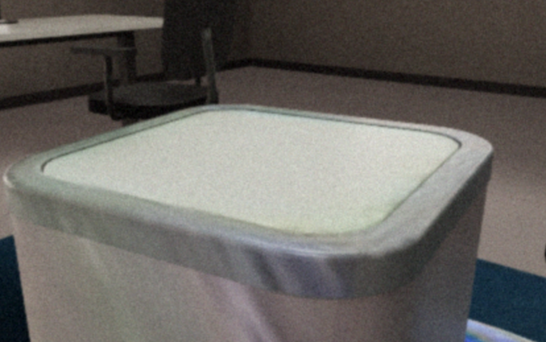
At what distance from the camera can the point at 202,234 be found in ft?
0.500

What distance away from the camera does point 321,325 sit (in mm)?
147

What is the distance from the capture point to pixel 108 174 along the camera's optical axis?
0.194 metres

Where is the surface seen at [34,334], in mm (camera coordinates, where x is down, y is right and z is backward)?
(54, -79, -203)

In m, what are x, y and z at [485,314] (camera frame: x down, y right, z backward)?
(0.100, 0.148, -0.443)

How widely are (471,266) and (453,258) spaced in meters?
0.039

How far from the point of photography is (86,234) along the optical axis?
174 millimetres

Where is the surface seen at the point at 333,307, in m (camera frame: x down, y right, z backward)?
(0.031, 0.014, -0.145)

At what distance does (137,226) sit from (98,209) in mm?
14

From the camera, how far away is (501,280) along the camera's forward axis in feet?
1.615

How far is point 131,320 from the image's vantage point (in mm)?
175

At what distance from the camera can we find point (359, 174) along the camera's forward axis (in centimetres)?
19.6

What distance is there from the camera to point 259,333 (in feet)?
0.502

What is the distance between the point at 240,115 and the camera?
0.908 ft

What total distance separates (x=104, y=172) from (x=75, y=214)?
0.085 feet

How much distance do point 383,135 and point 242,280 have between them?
114mm

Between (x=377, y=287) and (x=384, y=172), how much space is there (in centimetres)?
6.1
